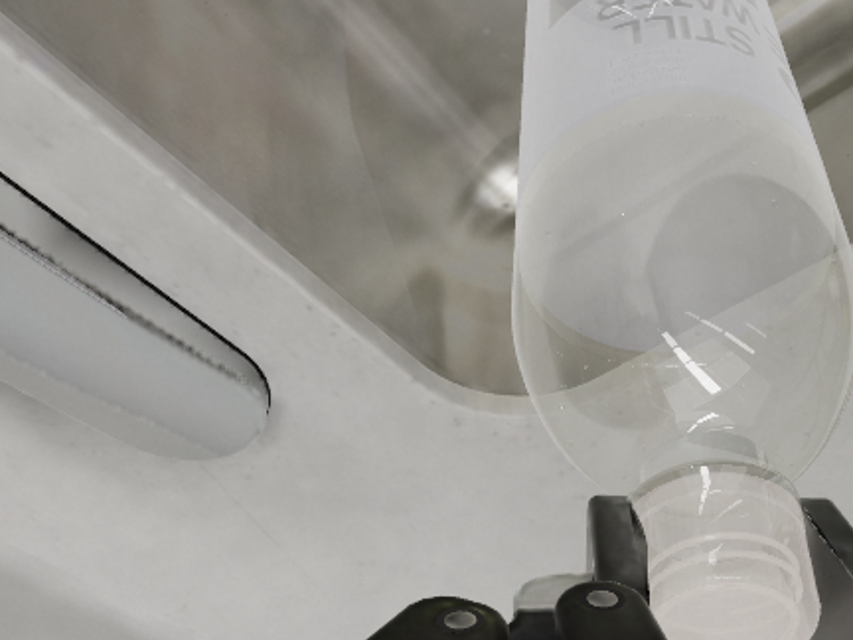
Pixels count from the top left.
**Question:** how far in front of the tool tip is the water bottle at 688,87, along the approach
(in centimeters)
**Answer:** About 5.1 cm, forward only.

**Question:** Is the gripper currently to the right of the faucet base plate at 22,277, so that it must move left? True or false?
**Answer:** true

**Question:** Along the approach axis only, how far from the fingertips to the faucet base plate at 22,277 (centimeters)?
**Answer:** Approx. 11.6 cm.

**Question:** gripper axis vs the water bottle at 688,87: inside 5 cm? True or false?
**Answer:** false

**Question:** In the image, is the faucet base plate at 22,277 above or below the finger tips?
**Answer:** In the image, the faucet base plate at 22,277 is above the finger tips.

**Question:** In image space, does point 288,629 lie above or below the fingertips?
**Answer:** In the photo, point 288,629 is below the fingertips.

